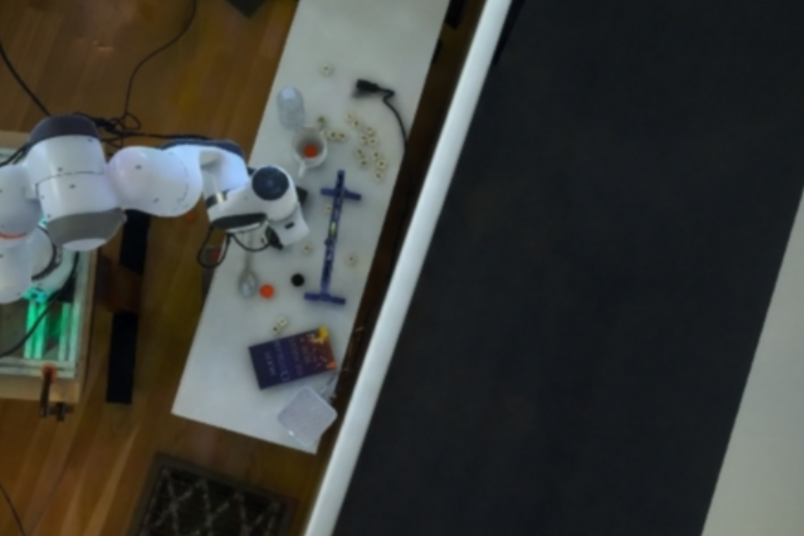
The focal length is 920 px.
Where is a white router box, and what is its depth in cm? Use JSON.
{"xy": [312, 409], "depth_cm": 202.0}
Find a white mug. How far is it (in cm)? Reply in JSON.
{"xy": [309, 138], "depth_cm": 225.9}
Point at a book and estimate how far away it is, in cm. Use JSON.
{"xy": [278, 356], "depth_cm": 219.8}
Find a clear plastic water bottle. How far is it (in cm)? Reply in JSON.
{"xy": [294, 120], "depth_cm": 219.3}
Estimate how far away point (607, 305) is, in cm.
294.4
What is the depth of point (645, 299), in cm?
295.7
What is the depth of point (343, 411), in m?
2.830
